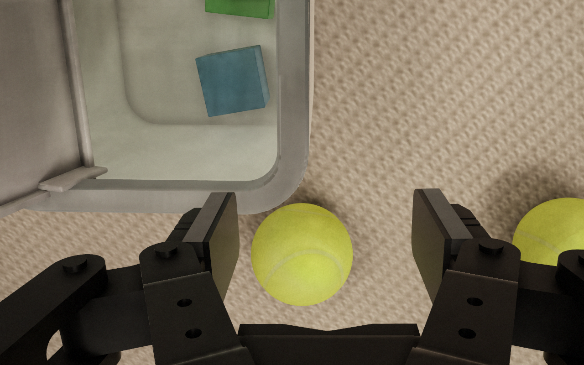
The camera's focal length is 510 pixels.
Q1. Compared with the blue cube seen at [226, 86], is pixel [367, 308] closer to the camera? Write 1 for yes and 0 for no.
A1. 0

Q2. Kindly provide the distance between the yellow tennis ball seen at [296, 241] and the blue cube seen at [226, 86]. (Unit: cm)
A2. 10.1 cm.

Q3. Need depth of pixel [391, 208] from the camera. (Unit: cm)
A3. 35.8 cm.

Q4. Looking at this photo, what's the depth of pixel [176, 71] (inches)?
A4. 13.0 in.

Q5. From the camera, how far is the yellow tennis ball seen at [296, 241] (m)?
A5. 0.304 m.

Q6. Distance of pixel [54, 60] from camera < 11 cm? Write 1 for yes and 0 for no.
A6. 0

